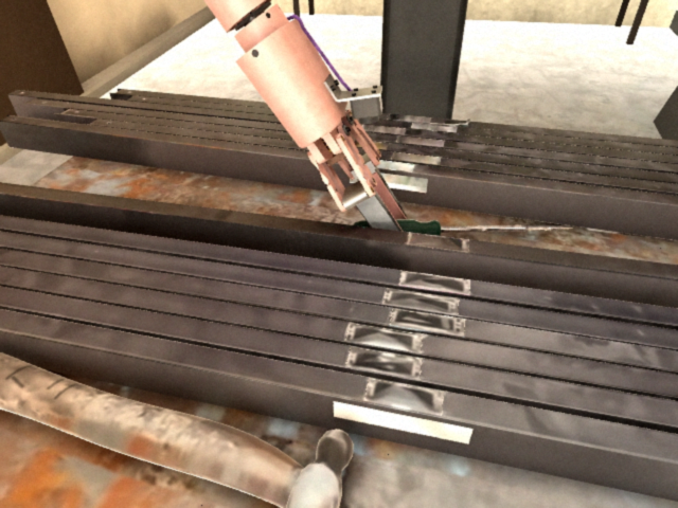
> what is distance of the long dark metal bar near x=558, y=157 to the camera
0.504 meters
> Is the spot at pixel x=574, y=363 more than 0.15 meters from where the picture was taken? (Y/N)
Y
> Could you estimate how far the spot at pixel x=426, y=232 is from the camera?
0.446 meters
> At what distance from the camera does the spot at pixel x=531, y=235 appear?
0.463 meters
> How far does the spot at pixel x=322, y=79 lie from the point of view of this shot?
0.382 meters
